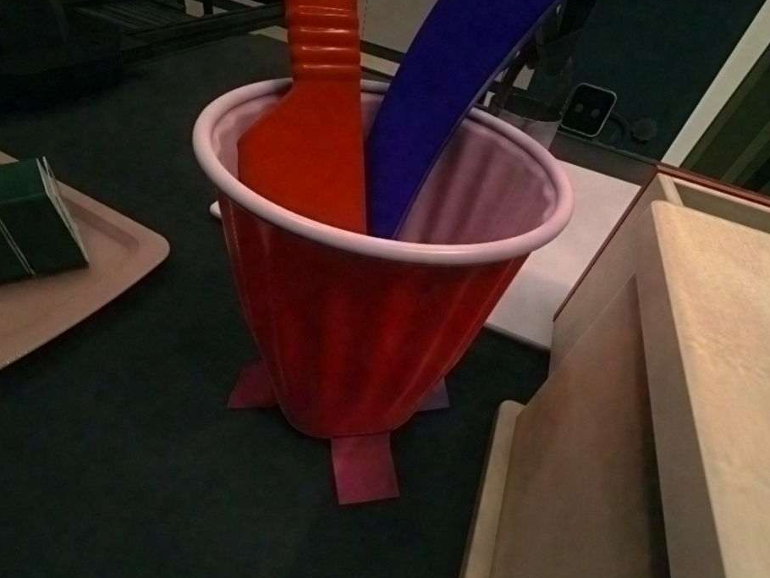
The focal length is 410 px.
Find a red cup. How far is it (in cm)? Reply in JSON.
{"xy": [491, 199], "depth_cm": 14.1}
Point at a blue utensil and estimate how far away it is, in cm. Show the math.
Position in the image: (451, 75)
Opposite edges: (420, 27), (494, 80)
Span in the image = √((494 - 420)² + (80 - 27)²) = 91 px
Physical span ≈ 2.7 cm
Distance from the camera = focal length × physical span / span in the image = 410 × 2.7 / 91 = 12.2 cm
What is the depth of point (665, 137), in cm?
116.0
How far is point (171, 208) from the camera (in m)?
0.258
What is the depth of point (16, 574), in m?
0.124
